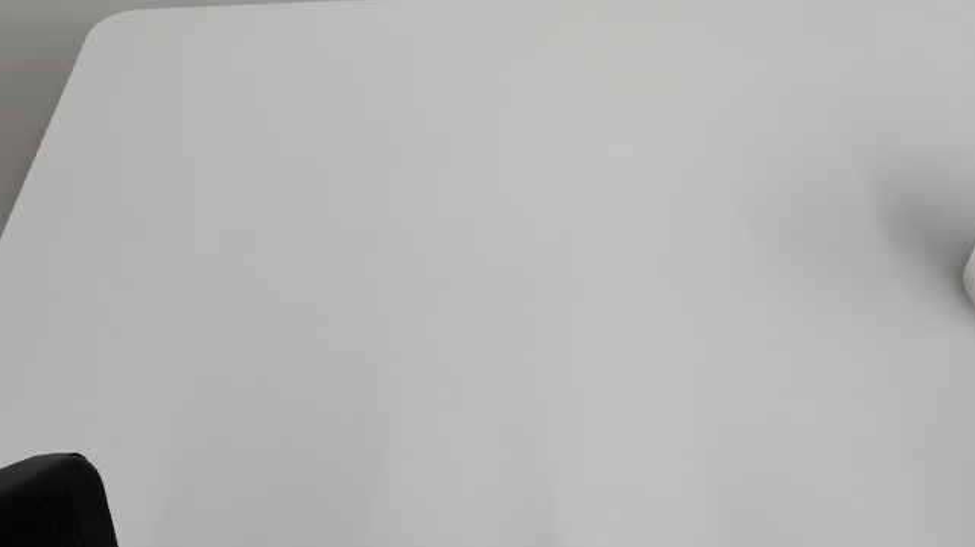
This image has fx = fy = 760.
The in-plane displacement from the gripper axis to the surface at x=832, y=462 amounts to 12.7 cm right and 13.3 cm down.
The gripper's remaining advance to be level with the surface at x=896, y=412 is 24.7 cm.
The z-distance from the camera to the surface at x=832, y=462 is 34.2 cm.
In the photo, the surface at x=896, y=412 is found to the right of the gripper.
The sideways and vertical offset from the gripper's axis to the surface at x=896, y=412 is 16.2 cm right and 11.9 cm down.
